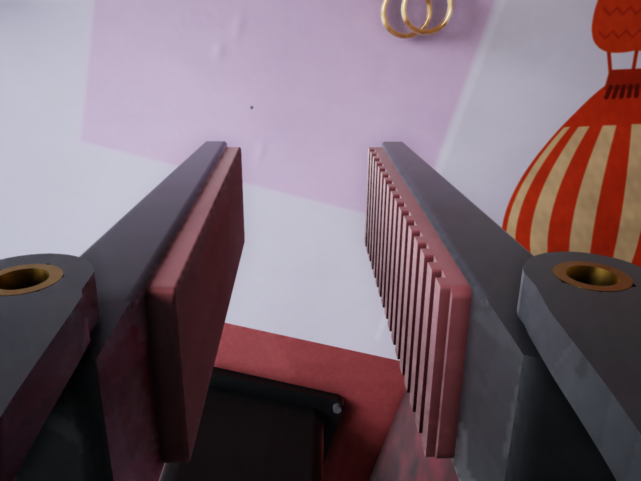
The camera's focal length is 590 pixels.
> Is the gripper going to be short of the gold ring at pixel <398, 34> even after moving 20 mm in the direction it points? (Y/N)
Y
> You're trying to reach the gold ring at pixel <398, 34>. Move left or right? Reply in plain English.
Right!
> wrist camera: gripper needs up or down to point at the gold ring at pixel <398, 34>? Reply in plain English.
Move the hand up.
